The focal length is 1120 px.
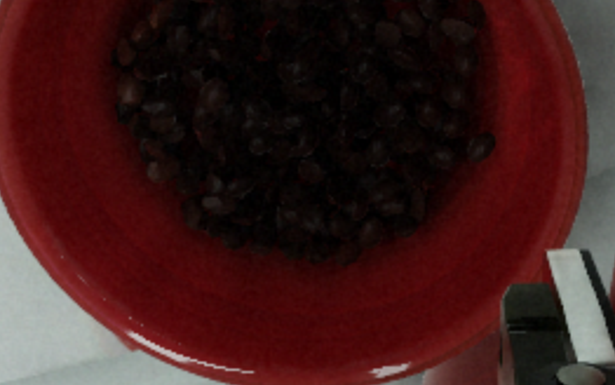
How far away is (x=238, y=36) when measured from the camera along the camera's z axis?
0.339m

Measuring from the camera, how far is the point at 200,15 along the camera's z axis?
13.55 inches

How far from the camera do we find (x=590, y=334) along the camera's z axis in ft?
0.441

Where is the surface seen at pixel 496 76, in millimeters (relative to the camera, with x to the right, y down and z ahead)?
(57, -35, 330)

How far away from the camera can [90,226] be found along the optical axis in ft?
1.115

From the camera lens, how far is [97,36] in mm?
333

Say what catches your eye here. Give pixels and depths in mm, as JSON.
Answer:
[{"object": "dark beans", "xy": [318, 59], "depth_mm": 334}]

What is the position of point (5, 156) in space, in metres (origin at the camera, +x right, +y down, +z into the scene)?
(-0.083, -0.010, 0.316)

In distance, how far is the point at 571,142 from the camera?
28.8cm

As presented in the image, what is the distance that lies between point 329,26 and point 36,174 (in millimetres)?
96

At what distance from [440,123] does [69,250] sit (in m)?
0.117

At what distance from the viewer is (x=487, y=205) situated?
33.4cm

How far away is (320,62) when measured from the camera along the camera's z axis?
1.097ft
